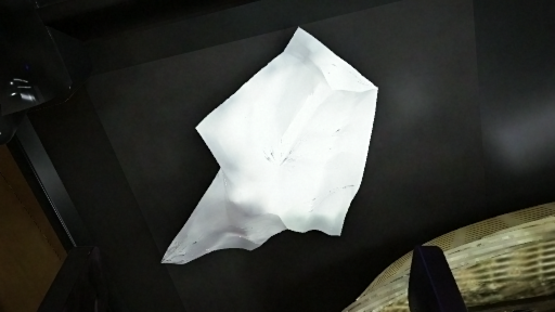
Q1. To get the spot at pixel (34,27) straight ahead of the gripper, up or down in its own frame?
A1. up

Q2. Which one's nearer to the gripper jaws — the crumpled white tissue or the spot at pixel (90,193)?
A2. the crumpled white tissue

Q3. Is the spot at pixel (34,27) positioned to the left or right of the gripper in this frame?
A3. left

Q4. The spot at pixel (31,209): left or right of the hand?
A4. left

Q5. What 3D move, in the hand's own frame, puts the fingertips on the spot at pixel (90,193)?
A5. 82 mm left; 33 mm down; 79 mm forward

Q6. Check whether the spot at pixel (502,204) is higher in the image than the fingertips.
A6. yes

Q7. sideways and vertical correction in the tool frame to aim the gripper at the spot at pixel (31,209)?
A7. 177 mm left; 121 mm down

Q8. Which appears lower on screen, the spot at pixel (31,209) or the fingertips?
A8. the fingertips

